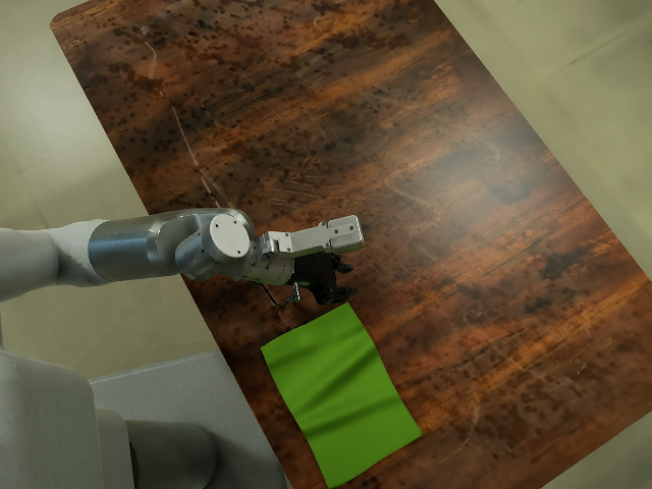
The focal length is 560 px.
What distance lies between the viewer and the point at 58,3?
6.782ft

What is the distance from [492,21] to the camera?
2.049 m

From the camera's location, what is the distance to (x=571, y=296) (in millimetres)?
978

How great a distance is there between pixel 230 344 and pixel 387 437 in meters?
0.300

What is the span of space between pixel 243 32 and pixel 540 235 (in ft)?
2.324

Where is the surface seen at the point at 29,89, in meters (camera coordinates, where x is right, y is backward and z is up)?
(-1.012, -1.956, 0.530)

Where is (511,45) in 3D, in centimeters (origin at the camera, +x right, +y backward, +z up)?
(67.4, -201.7, 72.2)

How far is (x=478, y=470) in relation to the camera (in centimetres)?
89.2

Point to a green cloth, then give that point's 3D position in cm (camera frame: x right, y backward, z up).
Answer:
(338, 380), at (2.1, -92.9, -22.5)

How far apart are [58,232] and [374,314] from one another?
508mm

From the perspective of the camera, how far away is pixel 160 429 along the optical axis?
3.315 feet

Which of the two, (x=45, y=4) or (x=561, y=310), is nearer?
(x=561, y=310)

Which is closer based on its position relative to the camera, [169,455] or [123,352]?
[169,455]

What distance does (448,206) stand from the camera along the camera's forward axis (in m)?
1.031

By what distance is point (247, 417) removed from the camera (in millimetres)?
1376

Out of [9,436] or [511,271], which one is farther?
[511,271]

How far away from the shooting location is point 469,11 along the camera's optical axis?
81.21 inches

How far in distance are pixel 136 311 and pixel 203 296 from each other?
0.826 metres
